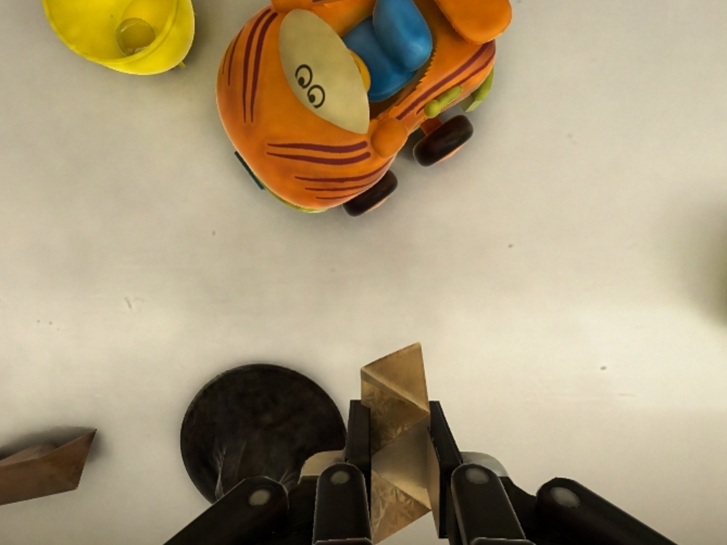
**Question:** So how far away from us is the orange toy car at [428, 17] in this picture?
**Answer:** 128 millimeters

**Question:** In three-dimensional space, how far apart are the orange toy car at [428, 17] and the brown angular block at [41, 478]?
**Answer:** 285 millimeters

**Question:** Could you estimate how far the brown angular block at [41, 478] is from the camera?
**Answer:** 195 millimeters

